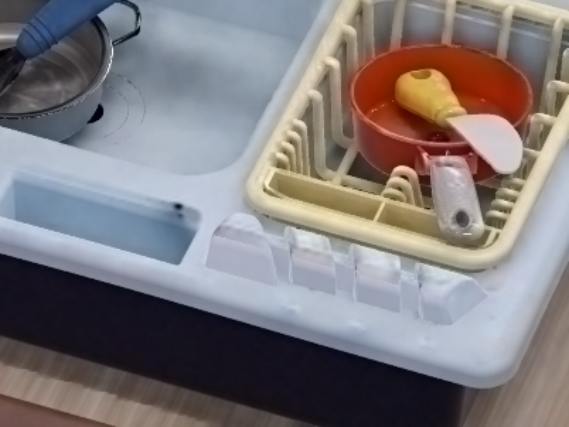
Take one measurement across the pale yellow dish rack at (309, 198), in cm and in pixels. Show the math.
True size ≈ 13.2 cm
Edge pixels: (298, 82), (560, 153)
Size in pixels = √((560 − 298)² + (153 − 82)²) = 271 px
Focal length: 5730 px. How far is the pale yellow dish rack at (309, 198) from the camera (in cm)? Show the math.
Distance from the camera = focal length × true size / size in pixels = 5730 × 13.2 / 271 = 279.1 cm
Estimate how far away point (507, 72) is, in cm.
282.9
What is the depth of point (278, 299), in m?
2.69
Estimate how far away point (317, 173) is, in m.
2.83
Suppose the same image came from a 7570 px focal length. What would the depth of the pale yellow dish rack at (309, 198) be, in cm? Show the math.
Distance from the camera = focal length × true size / size in pixels = 7570 × 13.2 / 271 = 368.7 cm
